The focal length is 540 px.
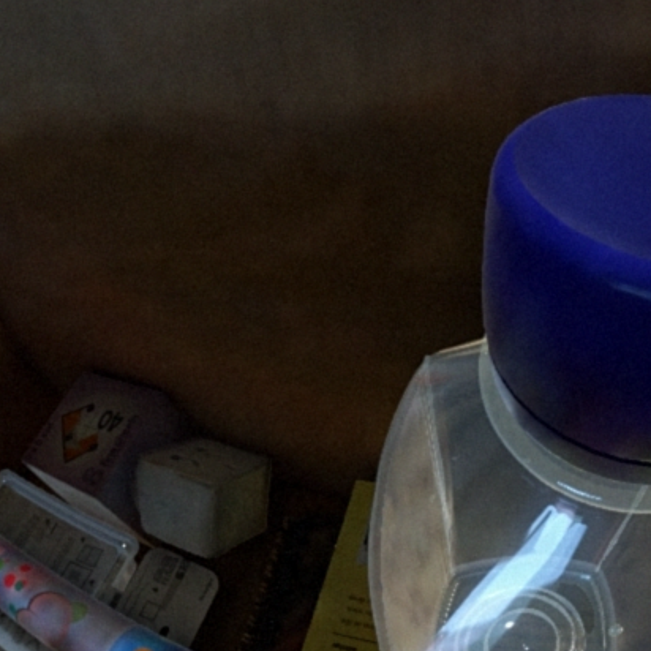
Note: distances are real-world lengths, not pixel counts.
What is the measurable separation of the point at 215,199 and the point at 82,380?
0.169 m

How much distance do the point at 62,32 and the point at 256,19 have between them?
0.208ft

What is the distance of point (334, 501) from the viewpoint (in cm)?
25.9

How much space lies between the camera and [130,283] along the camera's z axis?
0.202m

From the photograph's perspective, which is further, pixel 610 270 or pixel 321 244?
pixel 321 244

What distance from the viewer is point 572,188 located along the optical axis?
32 millimetres

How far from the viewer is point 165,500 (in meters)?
0.222

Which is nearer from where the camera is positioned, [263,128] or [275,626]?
[263,128]

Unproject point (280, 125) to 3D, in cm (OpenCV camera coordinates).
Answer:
(-1.1, -4.9, 12.6)

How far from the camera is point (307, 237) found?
151 mm

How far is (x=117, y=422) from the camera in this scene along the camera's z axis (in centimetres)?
24.6

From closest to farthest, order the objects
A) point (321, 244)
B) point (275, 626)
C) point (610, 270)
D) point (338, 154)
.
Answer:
point (610, 270)
point (338, 154)
point (321, 244)
point (275, 626)

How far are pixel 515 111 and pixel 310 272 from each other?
80mm

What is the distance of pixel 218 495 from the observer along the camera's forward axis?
0.704ft

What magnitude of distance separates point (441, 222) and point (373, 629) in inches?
5.65

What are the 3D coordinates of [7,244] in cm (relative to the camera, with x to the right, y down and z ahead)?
(-15.0, -3.6, 22.2)

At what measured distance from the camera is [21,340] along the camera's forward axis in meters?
0.294
